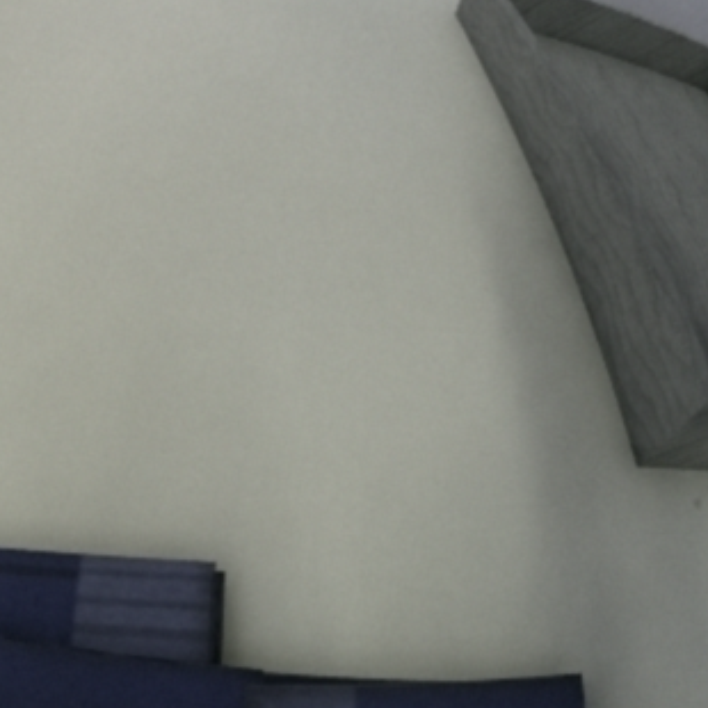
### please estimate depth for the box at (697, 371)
around 18.6 cm

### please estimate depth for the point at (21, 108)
around 25.9 cm

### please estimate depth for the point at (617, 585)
around 18.1 cm

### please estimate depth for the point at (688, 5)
around 46.4 cm

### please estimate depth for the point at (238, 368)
around 19.7 cm

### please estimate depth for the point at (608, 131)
around 34.2 cm

